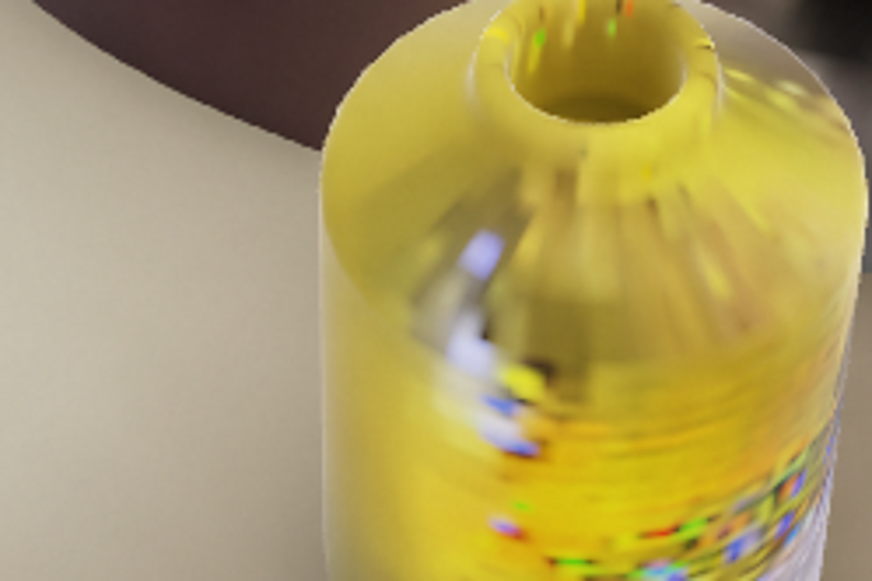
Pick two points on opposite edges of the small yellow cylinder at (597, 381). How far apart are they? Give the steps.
Physical span ≈ 6.3 cm
Edges: (322, 381), (843, 381)
Apparent span = 843 - 322 = 521 px
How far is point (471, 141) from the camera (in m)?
0.212
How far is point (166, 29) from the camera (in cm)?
34.7
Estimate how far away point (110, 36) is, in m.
0.360
